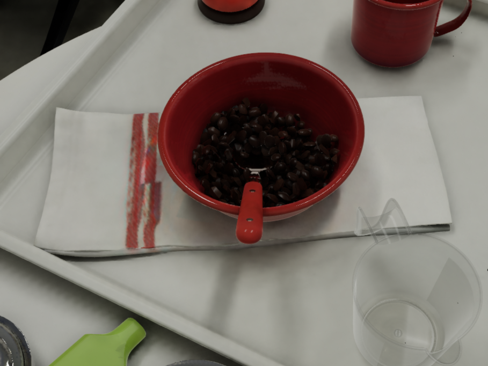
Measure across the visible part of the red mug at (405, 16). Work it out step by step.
True size ≈ 11.2 cm
Edge pixels: (352, 16), (468, 16)
Size in pixels = 468 - 352 = 116 px
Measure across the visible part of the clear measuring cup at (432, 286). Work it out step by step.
True size ≈ 8.4 cm
Edge pixels: (352, 286), (481, 286)
Size in pixels = 481 - 352 = 129 px
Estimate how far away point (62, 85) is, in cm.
56.4
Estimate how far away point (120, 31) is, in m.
0.61
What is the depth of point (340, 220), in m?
0.51
